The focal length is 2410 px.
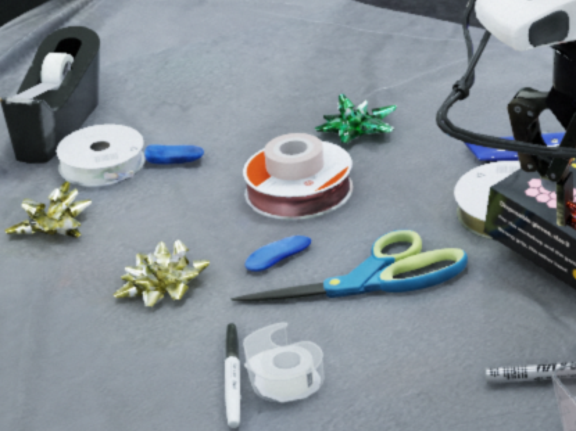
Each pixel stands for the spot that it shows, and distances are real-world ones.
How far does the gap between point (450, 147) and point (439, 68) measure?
149 millimetres

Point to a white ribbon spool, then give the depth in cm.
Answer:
[90,146], 227.8 cm

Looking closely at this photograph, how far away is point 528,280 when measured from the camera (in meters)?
2.05

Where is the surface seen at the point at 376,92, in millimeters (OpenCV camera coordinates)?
(86, -120, 2338)

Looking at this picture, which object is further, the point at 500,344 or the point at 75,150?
the point at 75,150

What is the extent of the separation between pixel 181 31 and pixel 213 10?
5.4 cm

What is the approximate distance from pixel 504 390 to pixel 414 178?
1.127 feet

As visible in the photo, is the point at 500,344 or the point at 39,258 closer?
the point at 500,344

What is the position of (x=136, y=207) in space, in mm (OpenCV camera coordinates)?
(-139, -8, 2209)

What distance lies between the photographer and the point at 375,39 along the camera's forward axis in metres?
2.45

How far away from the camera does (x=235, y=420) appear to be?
189.9cm

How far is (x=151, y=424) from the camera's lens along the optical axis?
75.68 inches

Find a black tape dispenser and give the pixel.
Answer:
[29, 119]

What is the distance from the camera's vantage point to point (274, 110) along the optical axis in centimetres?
233.8

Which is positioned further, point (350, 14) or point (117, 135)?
point (350, 14)

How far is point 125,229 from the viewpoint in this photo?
85.70 inches

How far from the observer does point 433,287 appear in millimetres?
2053

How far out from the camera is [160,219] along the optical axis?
218.6cm

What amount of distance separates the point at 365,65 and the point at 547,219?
1.459ft
